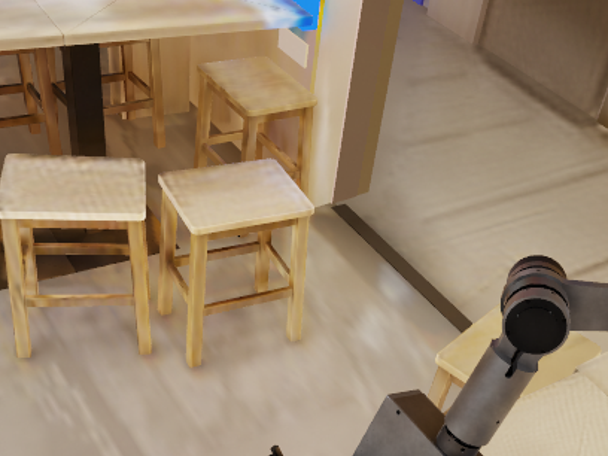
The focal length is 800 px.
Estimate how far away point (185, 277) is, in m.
2.37
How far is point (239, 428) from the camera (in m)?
1.98
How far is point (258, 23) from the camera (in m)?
2.02
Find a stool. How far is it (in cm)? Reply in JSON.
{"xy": [279, 97], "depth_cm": 237.4}
